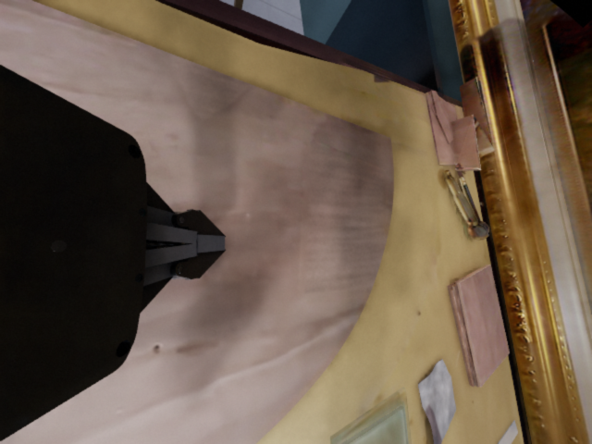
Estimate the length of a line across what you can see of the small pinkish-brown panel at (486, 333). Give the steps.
Real size ≈ 17.8 cm
Endpoints: (473, 272), (494, 370)
Size in the image = √((494 − 473)² + (370 − 272)²) = 100 px
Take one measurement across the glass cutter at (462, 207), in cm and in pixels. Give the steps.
Real size ≈ 13.5 cm
Endpoints: (445, 179), (482, 239)
Size in the image = √((482 − 445)² + (239 − 179)²) = 70 px
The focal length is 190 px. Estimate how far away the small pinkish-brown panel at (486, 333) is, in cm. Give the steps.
Distance from the camera = focal length × real size ÷ size in the image = 190 × 17.8 ÷ 100 = 33.8 cm
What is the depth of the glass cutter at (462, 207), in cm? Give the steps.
Distance from the camera = focal length × real size ÷ size in the image = 190 × 13.5 ÷ 70 = 36.6 cm
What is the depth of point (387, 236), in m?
0.279
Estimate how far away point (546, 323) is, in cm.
37.6
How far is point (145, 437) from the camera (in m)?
0.142
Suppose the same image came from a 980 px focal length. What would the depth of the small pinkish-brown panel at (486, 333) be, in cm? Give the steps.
Distance from the camera = focal length × real size ÷ size in the image = 980 × 17.8 ÷ 100 = 174.4 cm
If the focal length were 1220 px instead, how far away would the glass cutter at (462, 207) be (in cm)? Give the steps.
Distance from the camera = focal length × real size ÷ size in the image = 1220 × 13.5 ÷ 70 = 235.3 cm
